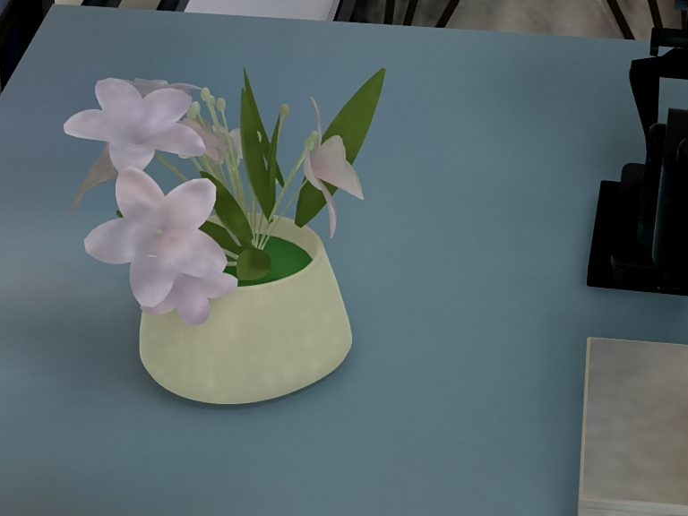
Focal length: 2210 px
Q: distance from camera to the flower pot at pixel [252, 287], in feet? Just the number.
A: 4.2
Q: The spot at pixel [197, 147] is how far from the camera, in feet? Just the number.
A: 4.1
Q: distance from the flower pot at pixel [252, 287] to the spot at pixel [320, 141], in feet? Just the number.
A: 0.3
